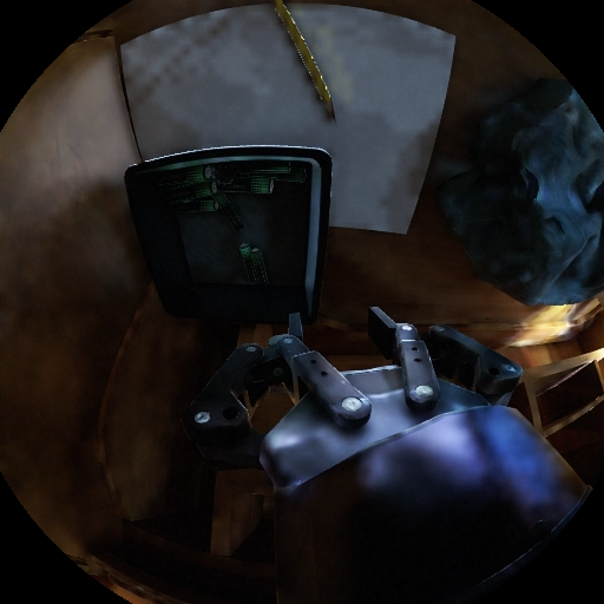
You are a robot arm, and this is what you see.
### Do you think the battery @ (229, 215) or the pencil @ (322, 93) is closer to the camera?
The pencil

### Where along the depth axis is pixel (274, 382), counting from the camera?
Roughly 11.5 centimeters

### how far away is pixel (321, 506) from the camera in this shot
Roughly 3.0 centimeters

